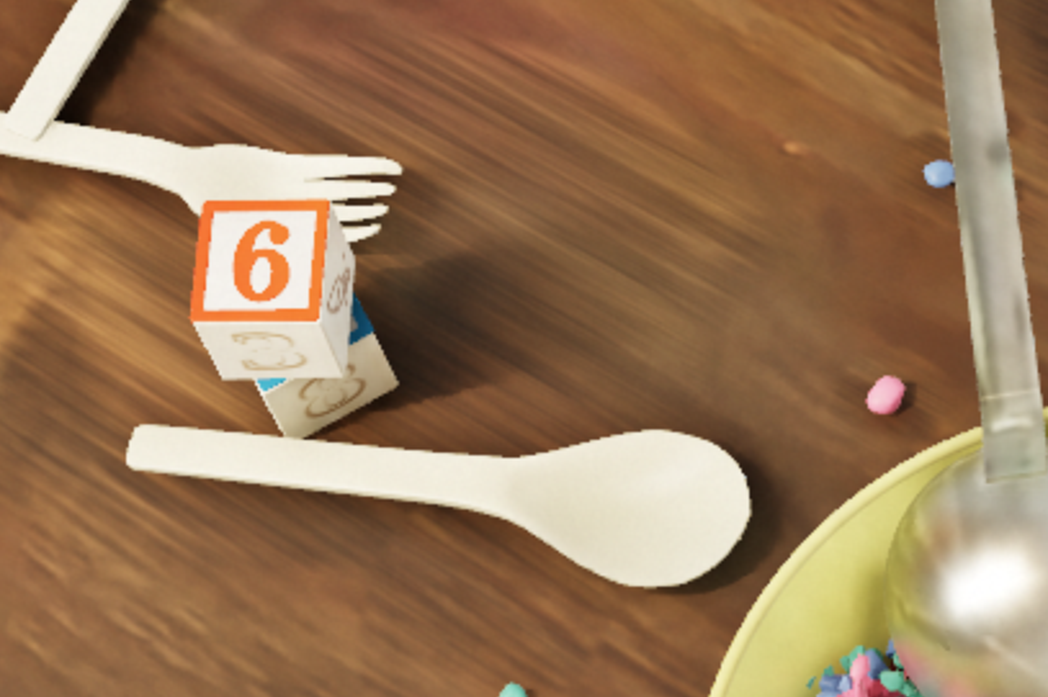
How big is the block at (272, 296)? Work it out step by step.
Actual span: about 4.1 cm
Endpoints: (272, 201), (272, 377)
Span in the image = 377 - 201 = 176 px
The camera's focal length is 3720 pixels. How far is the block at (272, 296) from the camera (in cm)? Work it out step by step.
Depth = focal length * actual span / span in the image = 3720 * 4.1 / 176 = 86.7 cm
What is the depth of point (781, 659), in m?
0.74
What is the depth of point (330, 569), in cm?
83.6
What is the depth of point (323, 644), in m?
0.83
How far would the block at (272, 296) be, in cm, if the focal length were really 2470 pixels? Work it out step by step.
Depth = focal length * actual span / span in the image = 2470 * 4.1 / 176 = 57.5 cm
